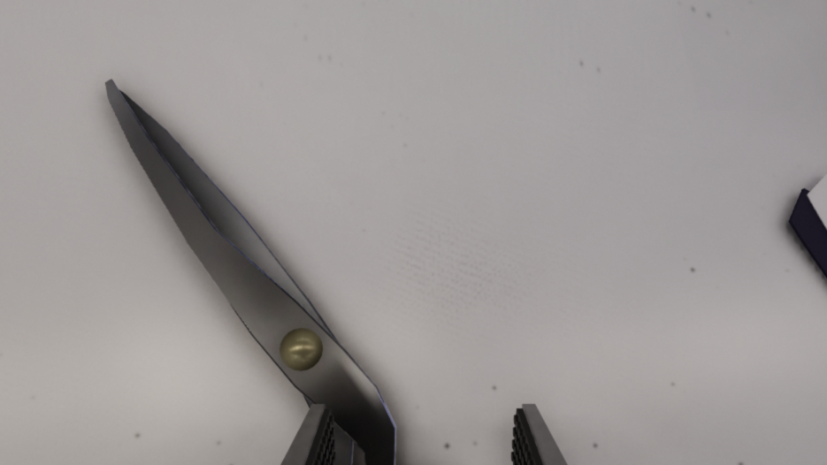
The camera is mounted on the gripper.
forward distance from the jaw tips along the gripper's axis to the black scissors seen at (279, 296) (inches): 1.3
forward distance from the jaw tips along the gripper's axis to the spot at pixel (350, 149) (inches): 3.4
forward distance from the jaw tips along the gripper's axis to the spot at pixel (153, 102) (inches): 3.5
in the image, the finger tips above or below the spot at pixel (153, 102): below
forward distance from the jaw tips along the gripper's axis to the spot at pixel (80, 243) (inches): 2.0
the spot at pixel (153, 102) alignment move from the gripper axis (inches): 4.7 to the left, 4.3 up
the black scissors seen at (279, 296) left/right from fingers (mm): 55 to the left
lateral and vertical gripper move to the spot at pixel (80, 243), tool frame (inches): 5.5 to the left, 2.1 up
